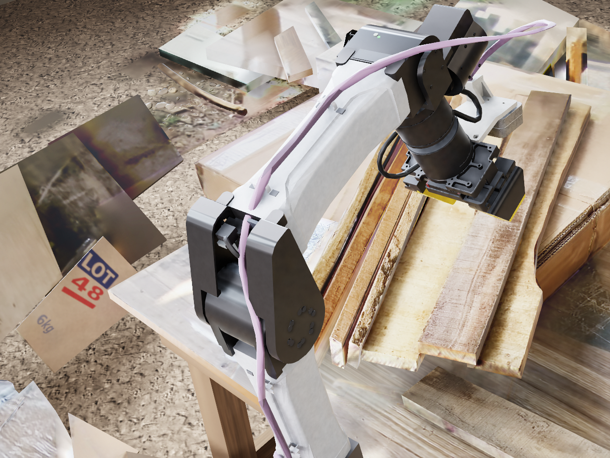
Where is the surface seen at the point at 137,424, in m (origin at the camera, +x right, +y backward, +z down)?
(-0.428, -2.019, 0.498)

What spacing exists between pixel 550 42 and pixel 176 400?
5.075ft

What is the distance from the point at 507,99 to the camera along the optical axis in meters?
0.84

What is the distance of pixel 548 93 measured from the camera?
1.41 metres

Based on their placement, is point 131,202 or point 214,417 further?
point 131,202

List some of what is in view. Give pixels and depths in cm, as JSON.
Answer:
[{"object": "wide greyish-brown board", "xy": [466, 323], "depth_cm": 96.4}, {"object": "bark-edged wood strip", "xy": [370, 314], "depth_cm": 99.6}, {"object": "long narrow wooden plank", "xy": [506, 418], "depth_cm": 96.6}]

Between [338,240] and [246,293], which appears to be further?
[338,240]

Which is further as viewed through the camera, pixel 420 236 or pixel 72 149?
pixel 72 149

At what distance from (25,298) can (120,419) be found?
39.2cm

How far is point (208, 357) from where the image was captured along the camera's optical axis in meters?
1.16

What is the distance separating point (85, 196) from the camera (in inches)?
86.84

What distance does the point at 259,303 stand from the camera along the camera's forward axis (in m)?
0.60

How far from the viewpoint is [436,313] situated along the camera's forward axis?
986 mm

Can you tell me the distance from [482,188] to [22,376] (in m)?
1.74

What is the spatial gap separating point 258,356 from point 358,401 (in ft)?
1.54

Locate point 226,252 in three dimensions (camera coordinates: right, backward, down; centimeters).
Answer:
(-6.5, -65.8, 1.9)

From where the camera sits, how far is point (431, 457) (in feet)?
3.20

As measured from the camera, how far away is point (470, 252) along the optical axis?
1.08 m
